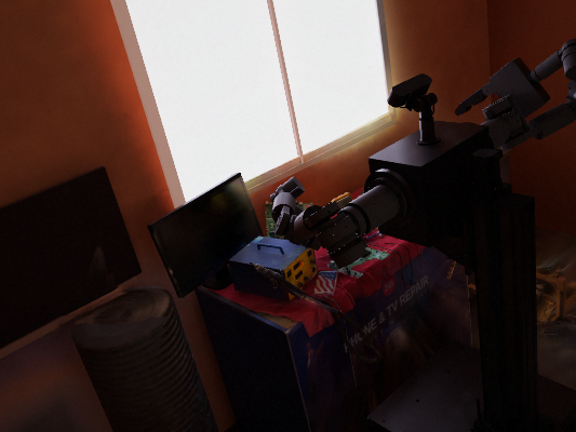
How far off is the flag patterned box at (x=322, y=283) from whoever took this picture (m)? Digits only.
2.1

How far away from the viewer does the hot air gun at (x=296, y=291) sit (m)? Digits only.
2.0

What's the camera depth reading for the looping cable at (x=327, y=306) (m)? Digits only.
2.0

What is the distance between the camera and pixel (x=509, y=197) (m)? Digits only.
1.5

In terms of distance to the camera, which is greater: pixel (x=198, y=407) or pixel (x=514, y=40)?
pixel (x=514, y=40)

Quick one: pixel (x=536, y=367) or the black monitor at (x=177, y=238), which is farther out from the camera?
black monitor at (x=177, y=238)

